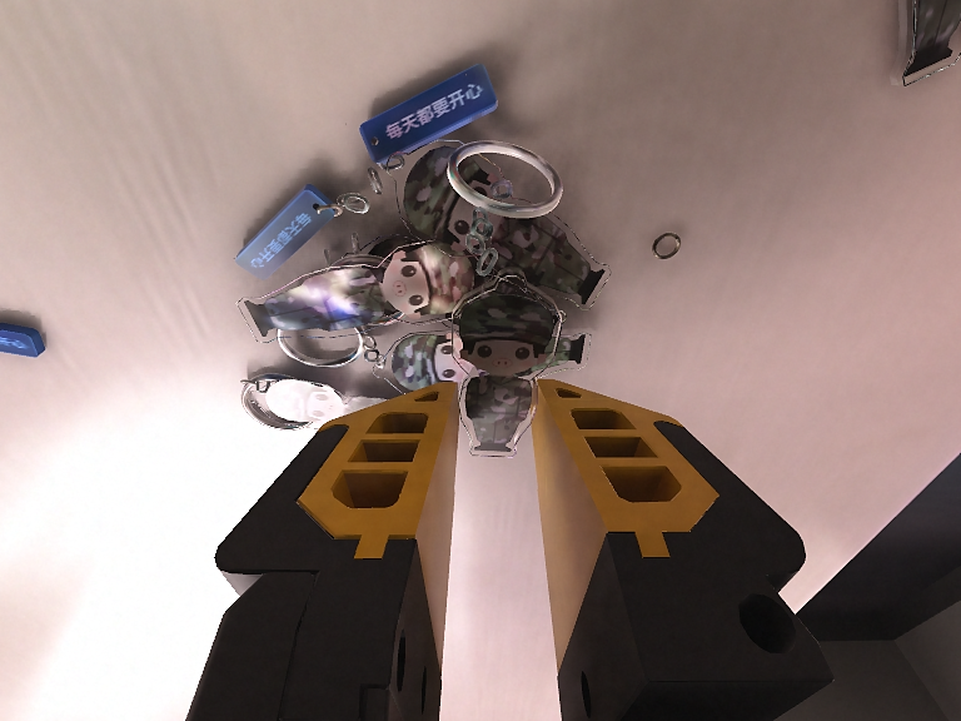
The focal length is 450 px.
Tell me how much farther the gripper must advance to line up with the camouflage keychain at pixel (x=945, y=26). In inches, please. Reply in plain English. It's 1.0 inches.
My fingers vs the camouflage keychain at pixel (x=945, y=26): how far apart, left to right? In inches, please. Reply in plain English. 3.5 inches to the right.
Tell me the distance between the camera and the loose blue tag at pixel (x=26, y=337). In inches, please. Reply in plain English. It's 5.0 inches away.
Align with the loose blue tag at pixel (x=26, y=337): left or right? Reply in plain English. Pretty sure it's left.
